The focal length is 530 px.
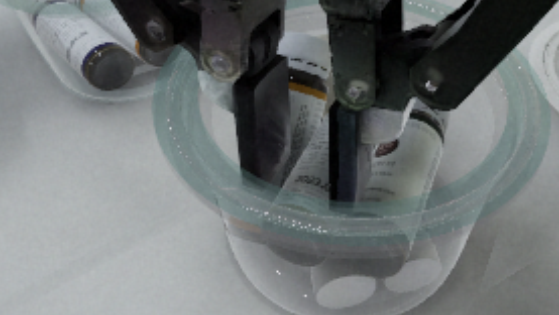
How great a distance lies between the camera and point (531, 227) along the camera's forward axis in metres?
0.21

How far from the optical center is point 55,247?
0.725 ft

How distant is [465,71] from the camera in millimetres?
109

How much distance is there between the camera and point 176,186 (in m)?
0.24

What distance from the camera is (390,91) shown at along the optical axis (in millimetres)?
126

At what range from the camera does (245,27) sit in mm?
130

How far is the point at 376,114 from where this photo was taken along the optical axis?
0.13 m

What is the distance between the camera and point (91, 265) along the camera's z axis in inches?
8.42

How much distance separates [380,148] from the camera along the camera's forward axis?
0.603 feet
